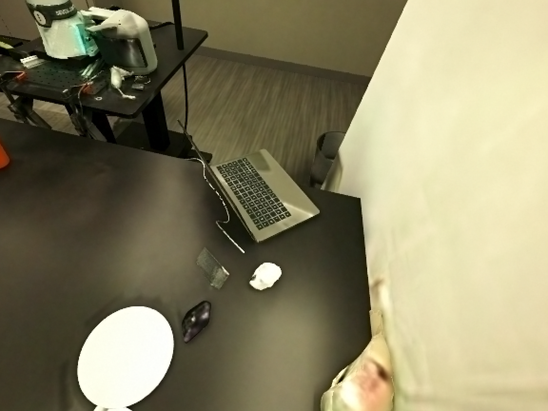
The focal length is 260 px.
> Would you say the plastic bag near (x=362, y=395) sits under 700 mm away from the camera?
Yes
> Quick one: the white rounded housing near (x=131, y=31) or the white oval disc near (x=146, y=343), which is farther out from the camera?
The white rounded housing
> Camera-wise, the translucent plastic packet near (x=212, y=268) or the clamp near (x=84, y=127), which is closer?
The translucent plastic packet
> What is the depth value of the laptop near (x=262, y=181)?
793 mm
> How far into the scene is the point at (x=32, y=252), counting from the camera?
552 mm
> Work out how far the point at (x=202, y=37) is from the camera's viewpoint.
1179 mm
